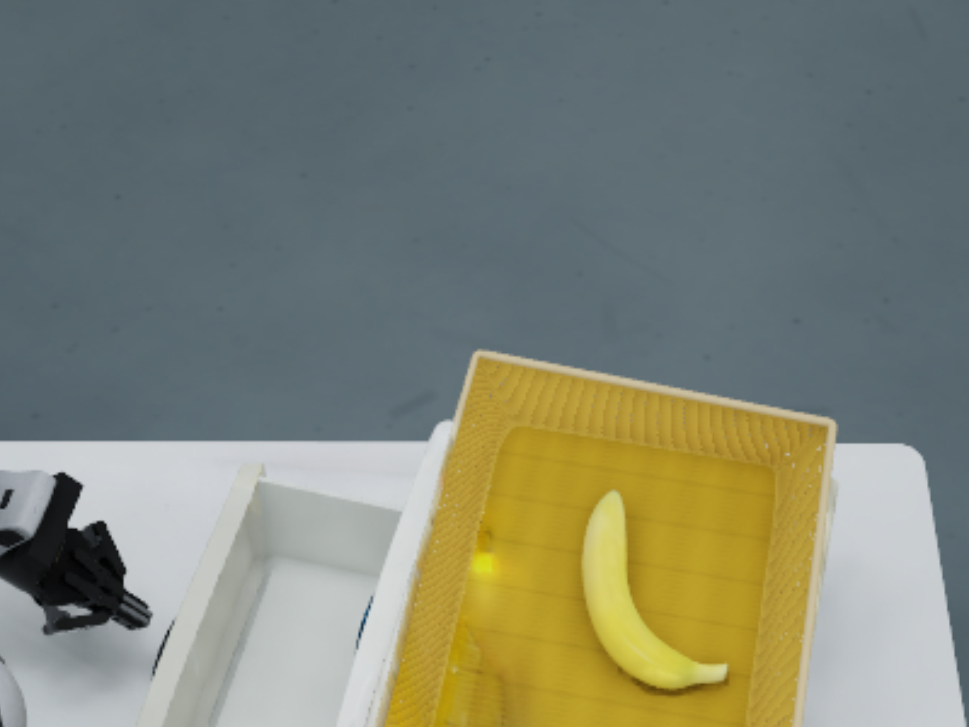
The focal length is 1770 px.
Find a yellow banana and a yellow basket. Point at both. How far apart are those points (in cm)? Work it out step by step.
Yellow banana: pixel (601, 602), depth ~ 146.9 cm
Yellow basket: pixel (715, 561), depth ~ 153.3 cm
Gap in the image plane ~ 10.9 cm
Depth gap = 153.3 - 146.9 = 6.4 cm
Distance = sqrt(gap in the image plane**2 + depth gap**2) = sqrt(10.9**2 + 6.4**2) = 12.6 cm
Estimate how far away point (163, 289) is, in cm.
313.9
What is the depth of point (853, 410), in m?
2.96
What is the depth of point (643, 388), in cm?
156.2
